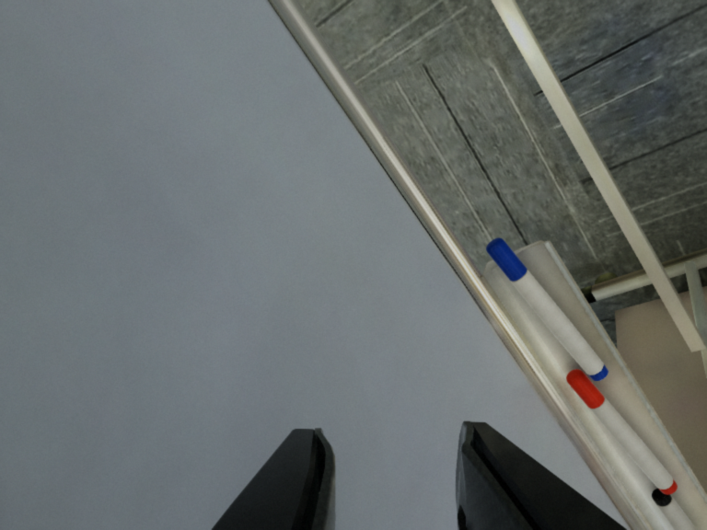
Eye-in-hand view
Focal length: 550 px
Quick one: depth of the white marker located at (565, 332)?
approx. 293 mm
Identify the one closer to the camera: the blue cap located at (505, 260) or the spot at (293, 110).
the spot at (293, 110)
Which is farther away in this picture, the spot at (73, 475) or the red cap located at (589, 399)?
the red cap located at (589, 399)
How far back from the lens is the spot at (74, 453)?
approx. 121 mm
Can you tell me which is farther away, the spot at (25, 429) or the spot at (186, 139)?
the spot at (186, 139)
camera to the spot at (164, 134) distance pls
approx. 173 mm
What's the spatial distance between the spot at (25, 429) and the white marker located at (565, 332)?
approx. 254 mm
